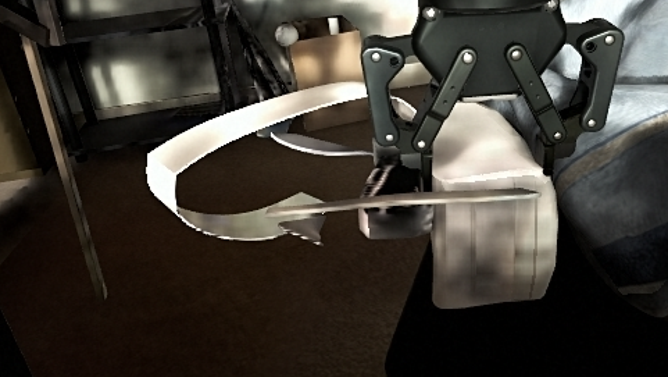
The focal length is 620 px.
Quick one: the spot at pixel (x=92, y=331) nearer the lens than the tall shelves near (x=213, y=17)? yes
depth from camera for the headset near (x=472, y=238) 1.1 feet
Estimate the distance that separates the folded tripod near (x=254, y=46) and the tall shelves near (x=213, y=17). 1.0 feet
